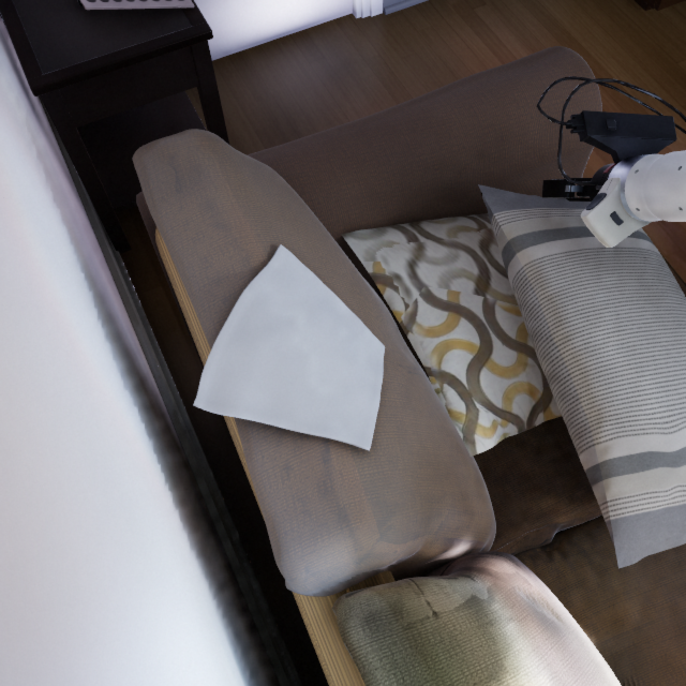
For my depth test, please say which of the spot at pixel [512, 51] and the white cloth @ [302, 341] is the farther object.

The spot at pixel [512, 51].

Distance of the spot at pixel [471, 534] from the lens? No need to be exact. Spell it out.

Ninety-six centimetres.

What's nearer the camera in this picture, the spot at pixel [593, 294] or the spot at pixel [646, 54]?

The spot at pixel [593, 294].

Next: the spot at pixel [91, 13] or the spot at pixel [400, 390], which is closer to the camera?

The spot at pixel [400, 390].

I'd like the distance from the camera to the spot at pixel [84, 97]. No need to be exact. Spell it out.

One hundred sixty centimetres.

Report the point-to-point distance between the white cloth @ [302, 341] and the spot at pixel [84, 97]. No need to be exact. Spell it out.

One hundred three centimetres.

